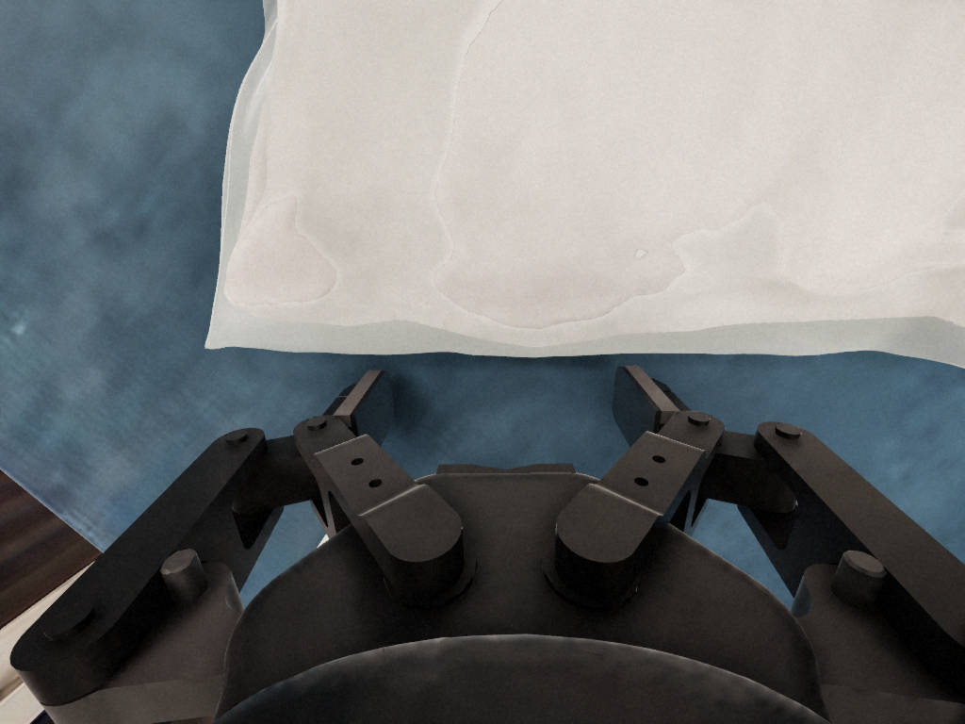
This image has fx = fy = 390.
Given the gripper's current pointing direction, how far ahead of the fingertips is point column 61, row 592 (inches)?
1.9 in.
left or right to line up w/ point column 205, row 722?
Left.
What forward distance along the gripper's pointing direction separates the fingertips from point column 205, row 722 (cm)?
2.2 cm.
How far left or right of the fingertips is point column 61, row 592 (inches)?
12.3 in left.
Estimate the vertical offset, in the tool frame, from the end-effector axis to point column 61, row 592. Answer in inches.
7.5 in down.
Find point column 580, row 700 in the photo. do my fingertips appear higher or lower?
Higher.
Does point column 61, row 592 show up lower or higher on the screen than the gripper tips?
Lower.
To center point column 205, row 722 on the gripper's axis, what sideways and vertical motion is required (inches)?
8.4 in left, then 11.4 in down.
